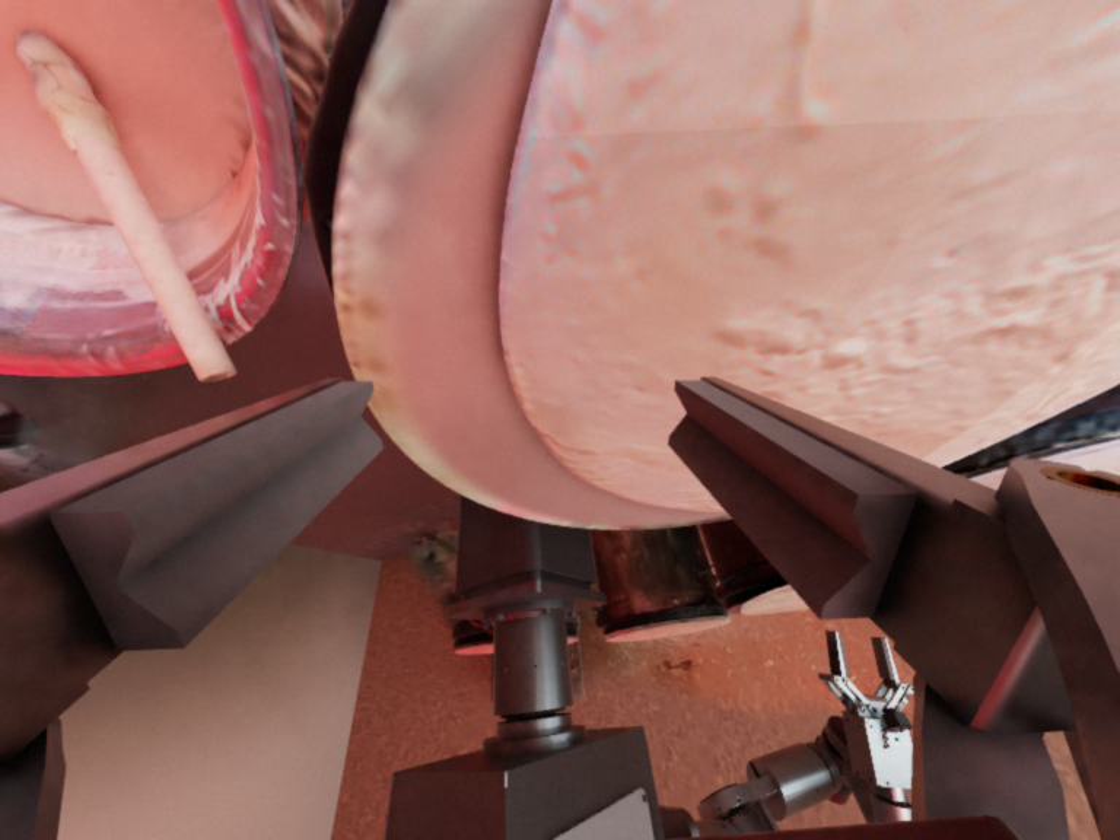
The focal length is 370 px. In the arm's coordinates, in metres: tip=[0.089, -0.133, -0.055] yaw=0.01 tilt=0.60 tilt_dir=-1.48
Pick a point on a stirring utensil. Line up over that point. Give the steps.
Stirring utensil: at (63, 78)
Where the gripper would land: (525, 339)
Error right in the image ≈ -0.292 m
Error up in the image ≈ 0.016 m
Image right, in the arm's axes = (cos(yaw), sin(yaw)) = (cos(0.01), sin(0.01)) = (1.000, 0.010)
Image up, in the arm's axes = (-sin(yaw), cos(yaw)) = (-0.010, 1.000)
Move = error right × image right + error up × image up = -0.292 × (1.000, 0.010) + 0.016 × (-0.010, 1.000) = (-0.292, 0.013) m
New position = tip + move = (0.089, -0.133) + (-0.292, 0.013) = (-0.203, -0.120) m
Length of the move = √((-0.292)² + 0.013²) = 0.292 m
Lined up before moving (within 0.02 m)? 0.292 ≥ 0.02, so no
